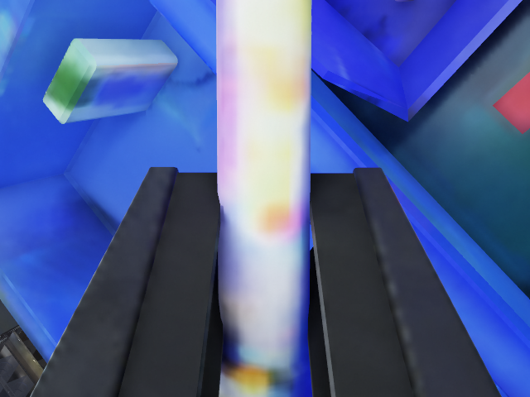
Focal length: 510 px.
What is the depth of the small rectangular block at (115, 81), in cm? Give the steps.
True size ~ 5.5 cm
Edges: (51, 81), (165, 81)
Size in the image = 165 - 51 = 114 px
Depth = focal length * true size / size in the image = 510 * 5.5 / 114 = 24.6 cm
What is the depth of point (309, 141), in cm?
7.4
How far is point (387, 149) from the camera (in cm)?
21.3
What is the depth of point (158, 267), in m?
0.065
